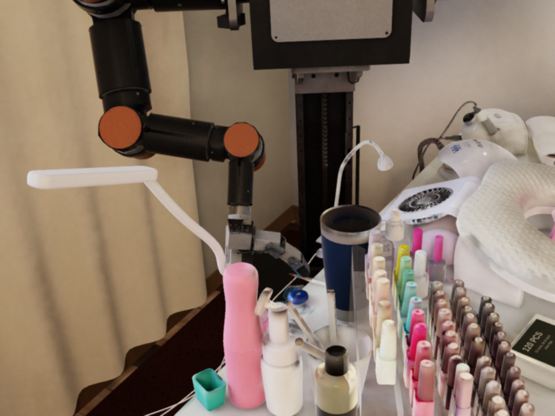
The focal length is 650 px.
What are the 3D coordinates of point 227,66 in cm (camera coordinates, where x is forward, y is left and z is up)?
(222.6, 17.1, 48.8)

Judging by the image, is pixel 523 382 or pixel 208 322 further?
pixel 208 322

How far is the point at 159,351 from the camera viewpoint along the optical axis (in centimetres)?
213.8

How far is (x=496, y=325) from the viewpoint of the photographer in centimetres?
87.8

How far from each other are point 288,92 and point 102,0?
1.455 m

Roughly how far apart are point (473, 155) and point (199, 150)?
0.565 meters

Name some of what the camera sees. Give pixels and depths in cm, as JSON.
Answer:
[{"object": "teal tub", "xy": [207, 389], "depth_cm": 89.7}, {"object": "black-capped bottle", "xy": [332, 399], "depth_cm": 71.3}, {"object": "white pump bottle", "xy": [283, 351], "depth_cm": 79.9}, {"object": "clamp lamp", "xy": [102, 177], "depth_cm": 64.9}]

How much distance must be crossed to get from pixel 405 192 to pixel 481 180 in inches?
6.01

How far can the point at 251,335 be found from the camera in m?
0.811

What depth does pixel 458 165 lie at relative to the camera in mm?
1335

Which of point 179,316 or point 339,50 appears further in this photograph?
point 179,316

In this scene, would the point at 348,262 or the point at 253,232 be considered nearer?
the point at 348,262

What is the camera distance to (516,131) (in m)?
1.528

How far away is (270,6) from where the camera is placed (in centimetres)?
120.5

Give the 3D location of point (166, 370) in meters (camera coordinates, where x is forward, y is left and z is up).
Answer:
(2.056, 0.354, -0.516)

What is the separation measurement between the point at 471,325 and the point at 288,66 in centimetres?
64.5

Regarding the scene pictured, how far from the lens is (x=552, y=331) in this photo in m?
0.932

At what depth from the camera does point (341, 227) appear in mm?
1019
